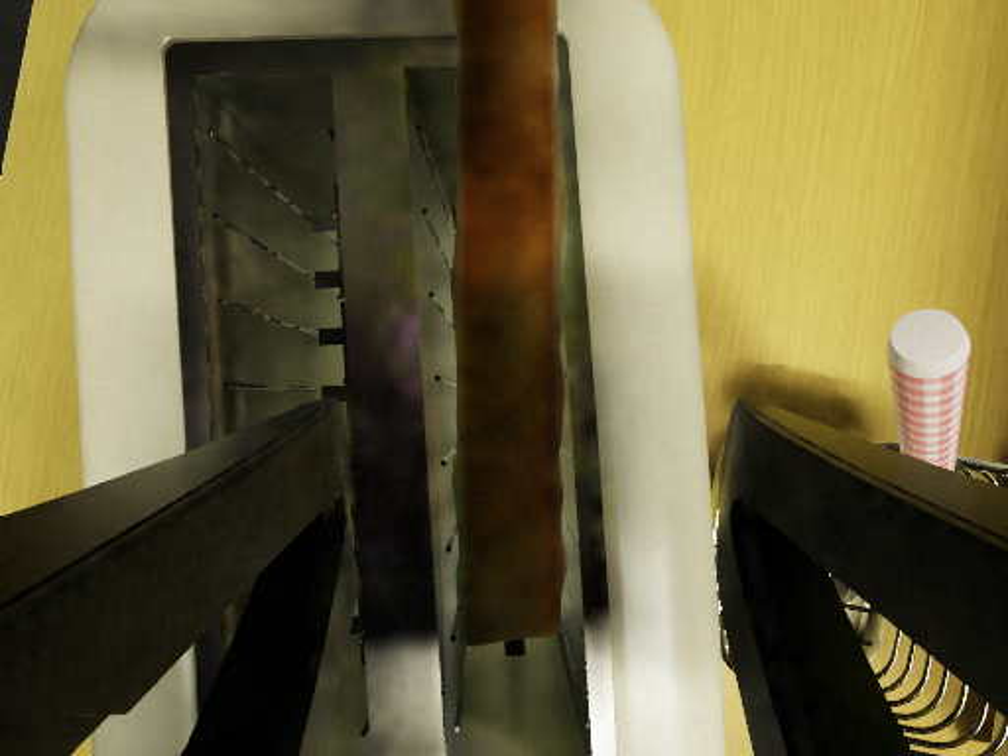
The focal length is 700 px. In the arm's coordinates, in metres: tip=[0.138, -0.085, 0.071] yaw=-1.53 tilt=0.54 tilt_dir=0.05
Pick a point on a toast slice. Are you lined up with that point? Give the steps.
Toast slice: pixel (512, 288)
Where the gripper would land: (525, 438)
Offset right in the image: about -0.002 m
Offset up in the image: about 0.023 m
Image right, in the arm's axes = (cos(yaw), sin(yaw)) = (cos(-1.53), sin(-1.53)) = (0.041, -0.999)
Image up, in the arm's axes = (-sin(yaw), cos(yaw)) = (0.999, 0.041)
Move = offset right * image right + offset up * image up = -0.002 * (0.041, -0.999) + 0.023 * (0.999, 0.041) = (0.023, 0.003) m
Goal = tip + move = (0.138, -0.085) + (0.023, 0.003) = (0.161, -0.082) m
Length of the move = sqrt(0.023^2 + 0.003^2) = 0.023 m
Lined up (within 0.02 m)? 0.023 >= 0.02, so no
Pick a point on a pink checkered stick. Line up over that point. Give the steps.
Pink checkered stick: pixel (926, 347)
Where the gripper would land: (525, 438)
Offset right in the image: about 0.077 m
Offset up in the image: about 0.016 m
Image right, in the arm's axes = (cos(yaw), sin(yaw)) = (cos(-1.53), sin(-1.53)) = (0.041, -0.999)
Image up, in the arm's axes = (-sin(yaw), cos(yaw)) = (0.999, 0.041)
Move = offset right * image right + offset up * image up = 0.077 * (0.041, -0.999) + 0.016 * (0.999, 0.041) = (0.019, -0.076) m
Goal = tip + move = (0.138, -0.085) + (0.019, -0.076) = (0.157, -0.161) m
Length of the move = sqrt(0.019^2 + (-0.076)^2) = 0.078 m
Lined up before moving (within 0.02 m)? 0.078 >= 0.02, so no
